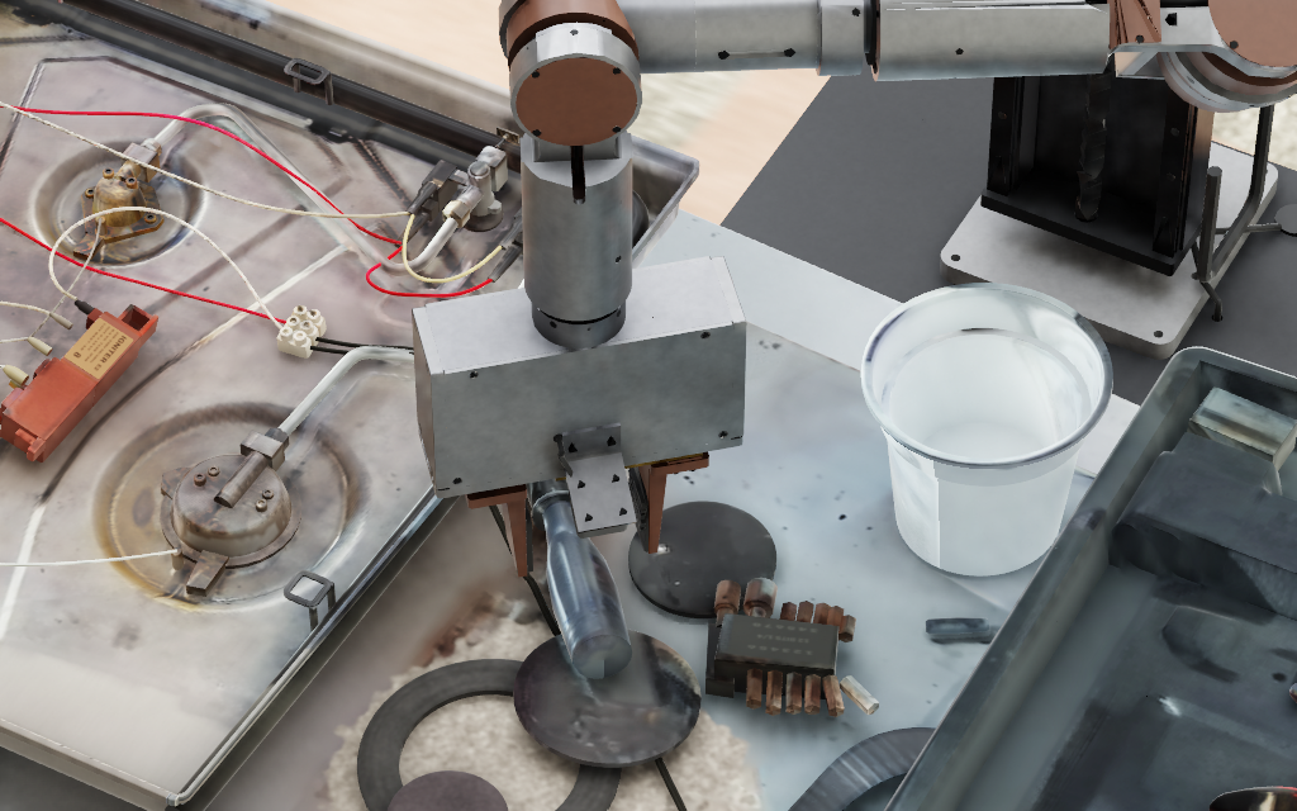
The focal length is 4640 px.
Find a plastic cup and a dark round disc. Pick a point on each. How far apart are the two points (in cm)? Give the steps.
Plastic cup: at (1011, 403), depth ≈ 230.2 cm
Dark round disc: at (570, 705), depth ≈ 221.3 cm
Offset in the image plane ≈ 26.1 cm
Depth offset = 230.2 - 221.3 = 8.9 cm
Straight-line distance = sqrt(offset in the image plane^2 + depth offset^2) = sqrt(26.1^2 + 8.9^2) = 27.6 cm
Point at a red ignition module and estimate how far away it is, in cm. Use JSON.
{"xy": [39, 421], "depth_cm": 229.7}
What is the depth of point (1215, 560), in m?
2.195
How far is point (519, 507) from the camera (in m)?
2.134
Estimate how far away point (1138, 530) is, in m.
2.198
